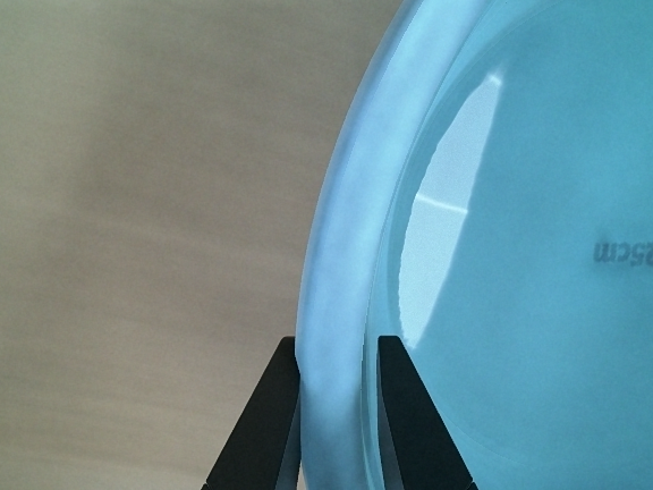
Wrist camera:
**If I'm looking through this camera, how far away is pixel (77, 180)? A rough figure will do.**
Approx. 24 cm

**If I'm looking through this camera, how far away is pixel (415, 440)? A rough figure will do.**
Approx. 11 cm

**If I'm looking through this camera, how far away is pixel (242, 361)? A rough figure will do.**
Approx. 27 cm

